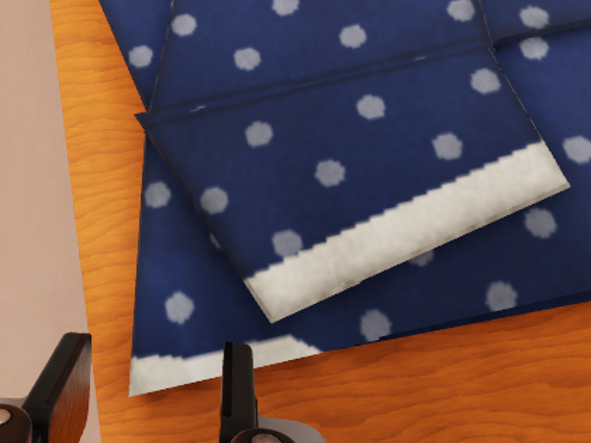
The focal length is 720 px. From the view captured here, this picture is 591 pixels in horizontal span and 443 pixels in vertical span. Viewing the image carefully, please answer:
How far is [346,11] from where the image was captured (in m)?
0.238

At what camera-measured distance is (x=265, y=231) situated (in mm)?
217

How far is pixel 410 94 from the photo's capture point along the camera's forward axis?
230 mm

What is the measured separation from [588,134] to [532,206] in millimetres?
30

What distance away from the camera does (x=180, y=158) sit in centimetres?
22.3

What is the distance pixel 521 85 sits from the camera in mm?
235

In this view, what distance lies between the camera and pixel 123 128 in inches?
9.45

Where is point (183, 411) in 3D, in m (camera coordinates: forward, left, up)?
(0.216, 0.034, -0.054)

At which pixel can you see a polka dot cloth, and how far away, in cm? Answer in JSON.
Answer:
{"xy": [422, 78], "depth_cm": 23.1}

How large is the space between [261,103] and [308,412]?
93 mm

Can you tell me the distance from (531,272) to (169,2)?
144 mm

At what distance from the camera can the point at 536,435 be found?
216 mm

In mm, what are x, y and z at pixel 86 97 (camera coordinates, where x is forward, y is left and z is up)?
(243, 74, 44)

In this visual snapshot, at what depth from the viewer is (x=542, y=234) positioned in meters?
0.222
